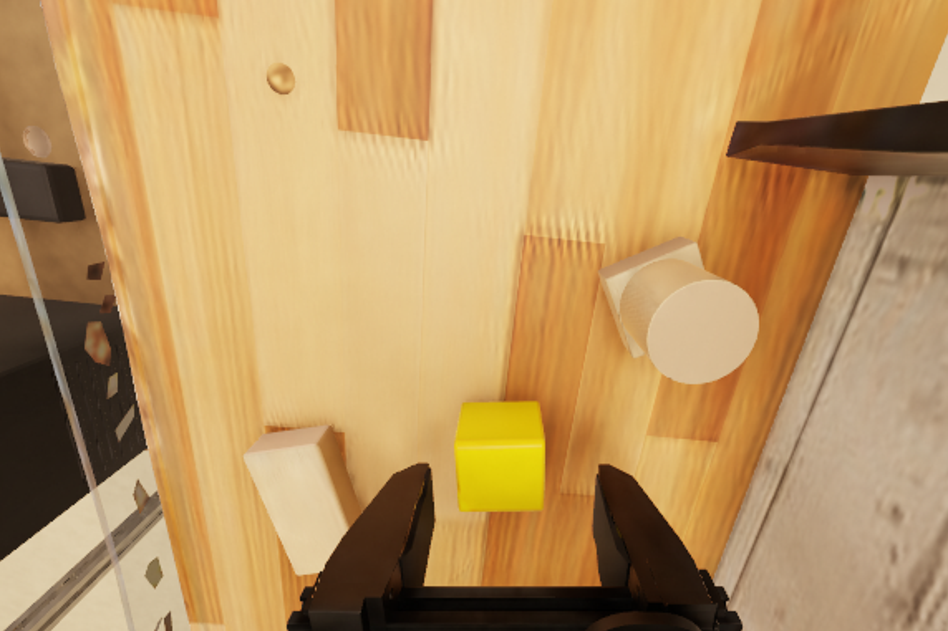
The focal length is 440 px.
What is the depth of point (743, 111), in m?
0.135
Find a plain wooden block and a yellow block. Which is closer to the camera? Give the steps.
Plain wooden block: pixel (304, 499), depth: about 16.7 cm
Yellow block: pixel (509, 467), depth: about 14.6 cm
Compare the depths: 14.6 < 16.7
Closer to the camera: yellow block
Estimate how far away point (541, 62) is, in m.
0.129
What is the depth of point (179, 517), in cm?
19.0
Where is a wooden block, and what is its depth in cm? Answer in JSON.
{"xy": [620, 272], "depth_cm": 13.8}
